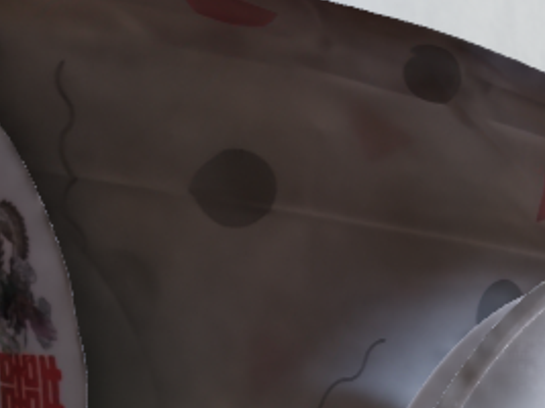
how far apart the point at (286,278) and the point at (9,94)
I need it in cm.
11.6 cm
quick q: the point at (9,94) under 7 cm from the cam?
no
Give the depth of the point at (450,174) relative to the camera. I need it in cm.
22.9 cm
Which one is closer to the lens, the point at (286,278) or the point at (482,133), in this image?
the point at (286,278)
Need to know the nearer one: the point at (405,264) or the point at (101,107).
the point at (101,107)
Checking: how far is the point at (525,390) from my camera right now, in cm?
14.9 cm
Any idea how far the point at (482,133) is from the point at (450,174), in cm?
2.7 cm
